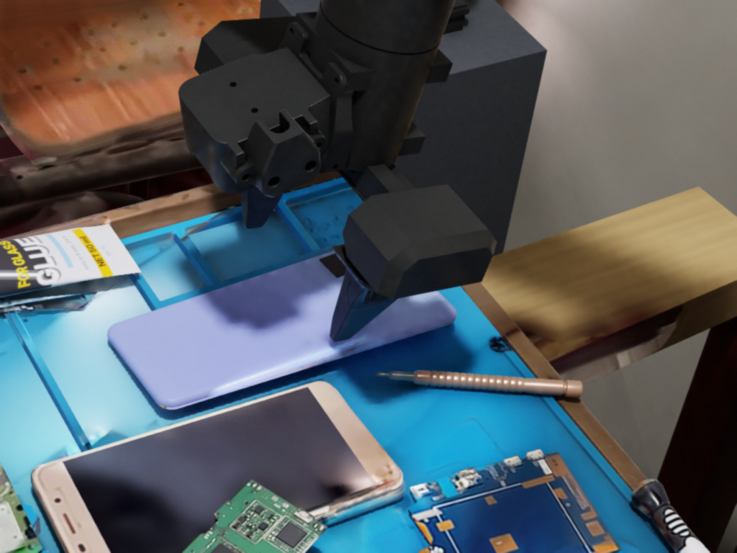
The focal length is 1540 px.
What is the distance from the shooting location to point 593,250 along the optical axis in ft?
2.938

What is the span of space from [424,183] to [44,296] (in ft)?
1.083

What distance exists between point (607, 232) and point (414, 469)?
246 mm

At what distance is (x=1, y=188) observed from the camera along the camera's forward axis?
4.325 ft

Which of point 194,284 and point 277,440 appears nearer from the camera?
point 277,440

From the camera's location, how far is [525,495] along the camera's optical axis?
72.0 centimetres

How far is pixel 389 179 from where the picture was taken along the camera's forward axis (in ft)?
2.320

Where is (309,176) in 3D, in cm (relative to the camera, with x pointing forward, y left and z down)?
(67.0, 2.6, -4.4)

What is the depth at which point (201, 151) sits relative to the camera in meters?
0.683

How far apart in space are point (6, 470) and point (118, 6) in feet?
2.394

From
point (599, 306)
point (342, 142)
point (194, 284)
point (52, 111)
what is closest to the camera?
point (342, 142)

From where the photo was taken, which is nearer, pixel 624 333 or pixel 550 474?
pixel 550 474

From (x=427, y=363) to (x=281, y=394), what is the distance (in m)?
0.085

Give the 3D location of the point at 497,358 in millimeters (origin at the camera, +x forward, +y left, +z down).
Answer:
(791, -66, 42)

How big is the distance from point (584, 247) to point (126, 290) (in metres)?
0.271

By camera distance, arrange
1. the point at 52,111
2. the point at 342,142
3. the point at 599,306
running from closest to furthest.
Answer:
the point at 342,142 < the point at 599,306 < the point at 52,111

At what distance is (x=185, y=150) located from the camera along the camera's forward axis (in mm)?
1424

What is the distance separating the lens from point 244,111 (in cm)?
67.3

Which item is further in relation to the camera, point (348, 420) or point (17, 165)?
point (17, 165)

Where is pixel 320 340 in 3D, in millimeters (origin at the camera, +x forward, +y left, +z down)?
(766, 24, 32)

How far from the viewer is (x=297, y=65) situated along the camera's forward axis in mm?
692

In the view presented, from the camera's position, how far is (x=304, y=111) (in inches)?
26.44

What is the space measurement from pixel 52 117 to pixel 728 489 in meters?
0.610
